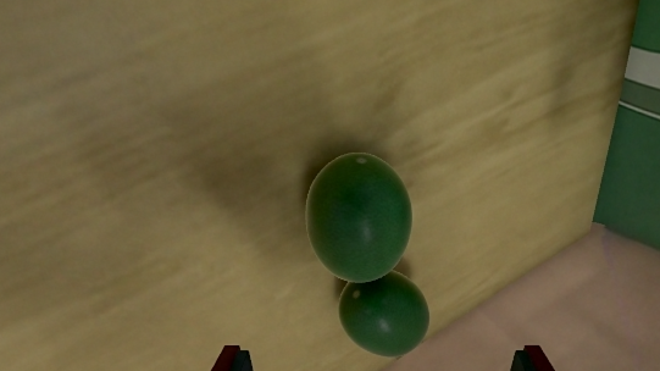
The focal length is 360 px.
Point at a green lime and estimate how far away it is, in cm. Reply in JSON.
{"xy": [365, 208], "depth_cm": 16.5}
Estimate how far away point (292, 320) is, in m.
0.252
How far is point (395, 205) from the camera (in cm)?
17.1
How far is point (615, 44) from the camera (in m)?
0.262
